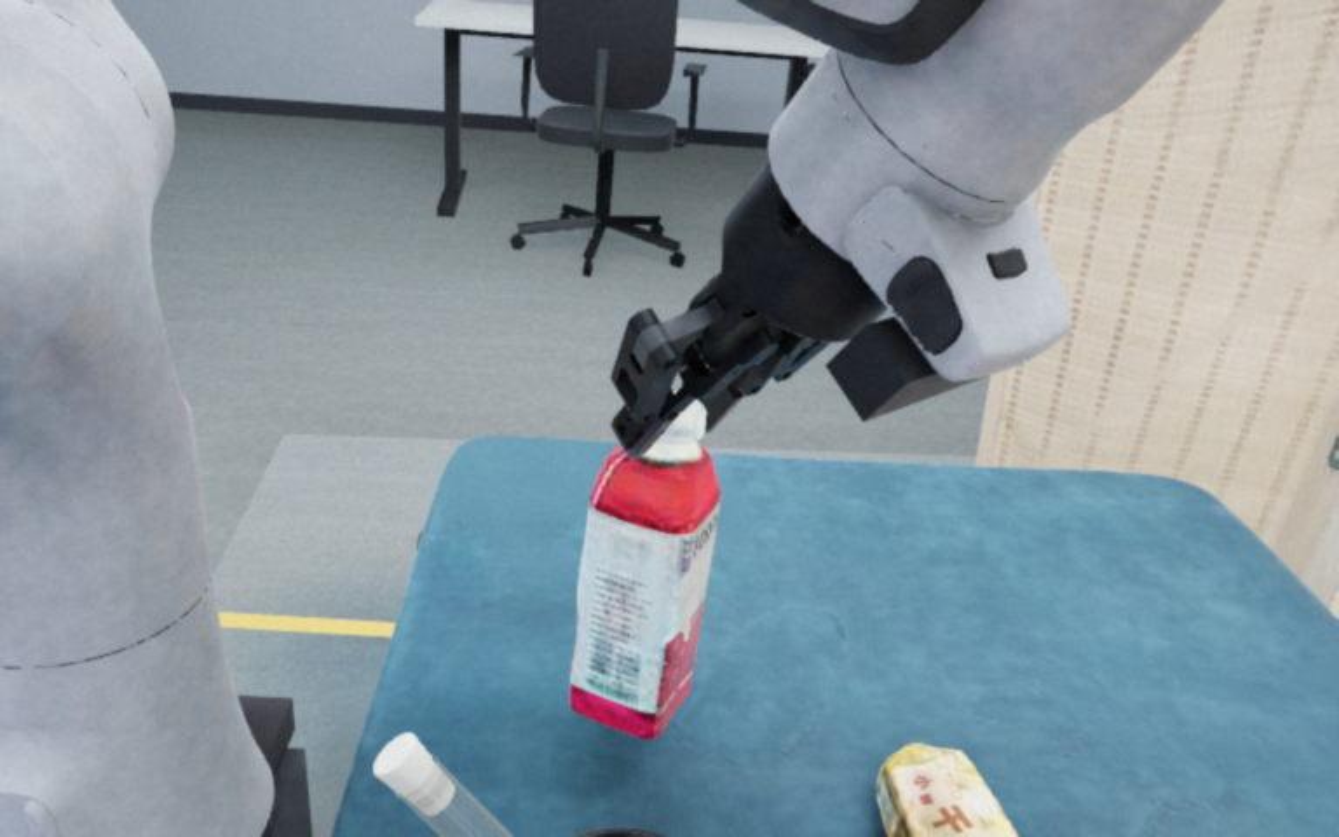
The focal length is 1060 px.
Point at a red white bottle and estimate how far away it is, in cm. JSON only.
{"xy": [670, 548], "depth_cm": 51.7}
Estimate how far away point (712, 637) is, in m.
0.73
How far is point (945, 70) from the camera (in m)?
0.32
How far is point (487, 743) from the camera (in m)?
0.62
